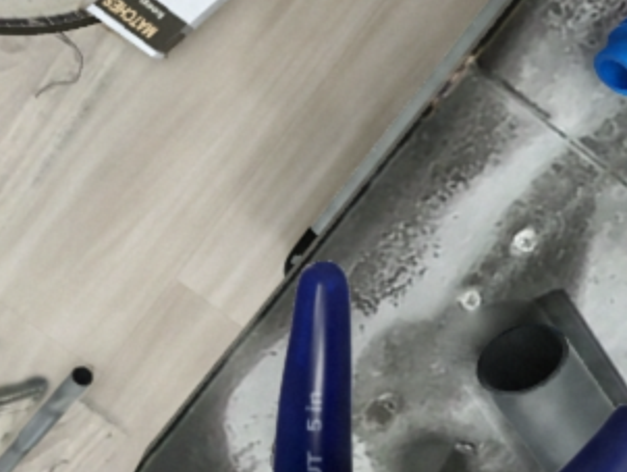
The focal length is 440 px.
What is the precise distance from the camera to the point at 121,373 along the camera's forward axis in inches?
19.36

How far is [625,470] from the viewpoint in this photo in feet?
0.34

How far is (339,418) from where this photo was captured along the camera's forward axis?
10.3 cm

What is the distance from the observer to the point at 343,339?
0.328 ft

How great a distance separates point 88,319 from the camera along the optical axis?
0.47 m

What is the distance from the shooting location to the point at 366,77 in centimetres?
40.2

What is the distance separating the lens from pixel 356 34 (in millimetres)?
390

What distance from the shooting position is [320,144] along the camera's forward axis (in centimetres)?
42.1
